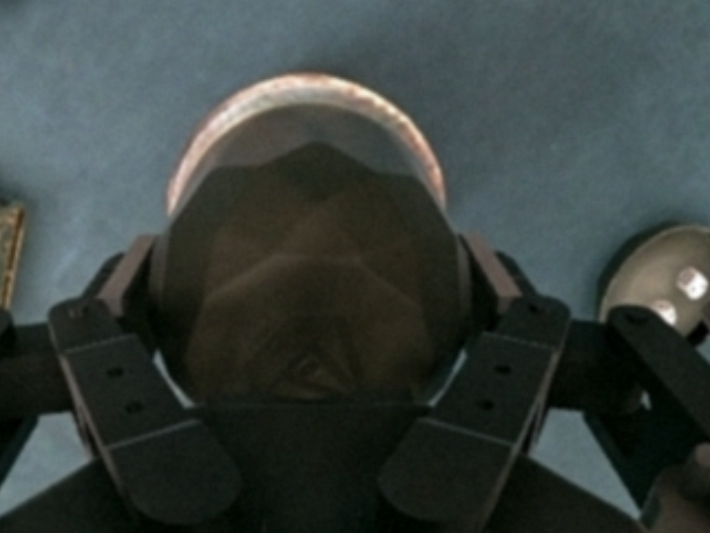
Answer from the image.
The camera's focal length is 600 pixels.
**Question:** Please tell me the depth of the spot at [436, 80] as seen from the camera.
**Answer:** 234 millimeters or so.

**Question:** Please tell me the depth of the spot at [158, 23] as seen from the camera.
**Answer:** 215 millimeters or so.

**Question:** Please tell me the depth of the spot at [122, 237] as seen from the camera.
**Answer:** 253 millimeters or so.

**Question:** Please tell me the depth of the spot at [430, 432] as seen from the camera.
**Answer:** 68 millimeters or so.

**Question:** Please tell me the depth of the spot at [439, 257] as seen from the camera.
**Answer:** 113 millimeters or so.

